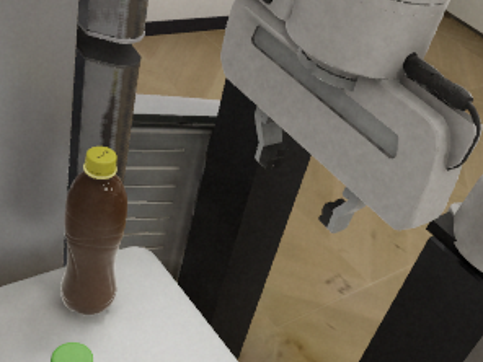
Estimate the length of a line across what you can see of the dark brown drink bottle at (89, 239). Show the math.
Actual size: about 5.6 cm
Endpoints: (66, 238), (120, 242)
Apparent size = sqrt((120 - 66)^2 + (242 - 238)^2) = 54 px
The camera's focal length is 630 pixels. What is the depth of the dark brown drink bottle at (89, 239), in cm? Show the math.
Distance = focal length * actual size / apparent size = 630 * 5.6 / 54 = 65.3 cm
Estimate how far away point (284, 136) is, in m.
1.156
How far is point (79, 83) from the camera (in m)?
0.681
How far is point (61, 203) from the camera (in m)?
0.766
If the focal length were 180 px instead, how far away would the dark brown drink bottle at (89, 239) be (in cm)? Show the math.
Distance = focal length * actual size / apparent size = 180 * 5.6 / 54 = 18.7 cm
